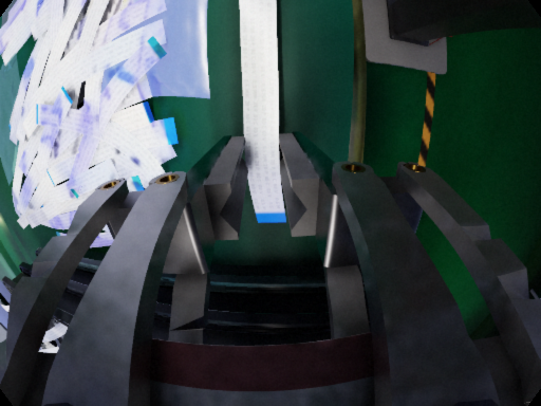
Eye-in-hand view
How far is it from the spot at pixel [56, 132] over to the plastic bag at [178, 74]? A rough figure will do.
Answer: 0.11 m
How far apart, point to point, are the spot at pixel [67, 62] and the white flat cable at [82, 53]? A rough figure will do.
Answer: 0.02 m
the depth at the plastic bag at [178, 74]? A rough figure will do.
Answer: 0.11 m
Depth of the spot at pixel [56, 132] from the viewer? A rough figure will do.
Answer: 0.11 m
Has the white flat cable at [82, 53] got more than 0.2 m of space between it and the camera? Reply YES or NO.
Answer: NO
